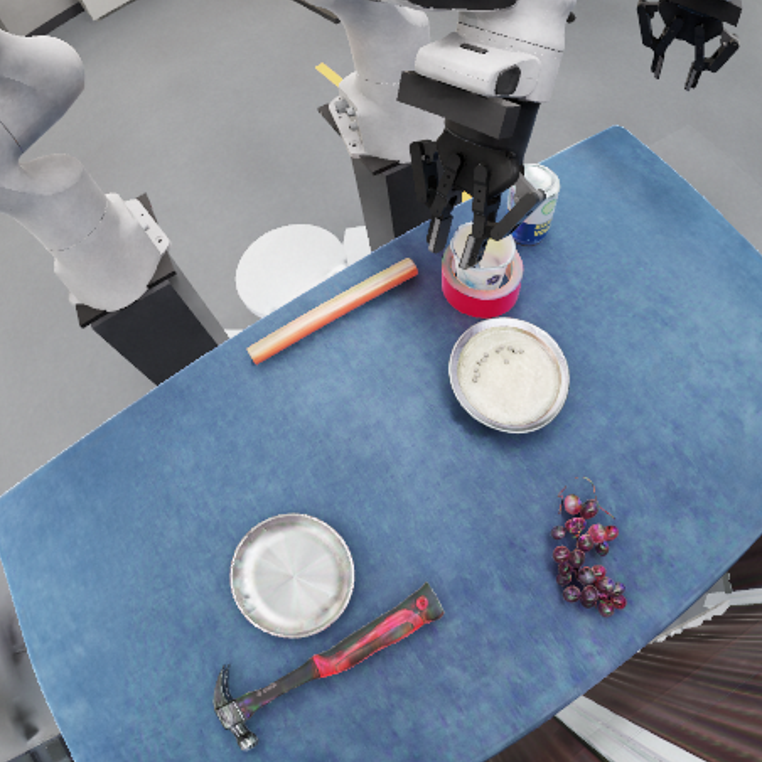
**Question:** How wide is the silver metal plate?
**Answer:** 13.8 cm

